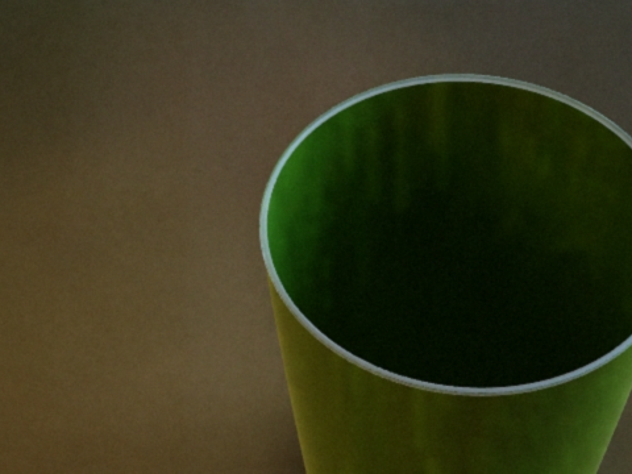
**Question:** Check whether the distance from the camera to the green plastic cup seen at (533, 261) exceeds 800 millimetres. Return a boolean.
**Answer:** False

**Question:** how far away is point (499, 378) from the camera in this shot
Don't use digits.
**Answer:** Six hundred fifty-five millimetres.

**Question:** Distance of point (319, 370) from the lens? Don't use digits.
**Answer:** Five hundred seventy-two millimetres.

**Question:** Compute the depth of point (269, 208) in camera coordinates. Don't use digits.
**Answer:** Five hundred eighty-nine millimetres.

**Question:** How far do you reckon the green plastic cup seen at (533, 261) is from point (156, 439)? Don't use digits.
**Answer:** Eighty-eight millimetres.

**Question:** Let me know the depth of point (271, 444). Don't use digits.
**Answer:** Six hundred fifty-three millimetres.

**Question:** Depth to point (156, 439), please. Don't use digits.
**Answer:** Six hundred fifty-three millimetres.

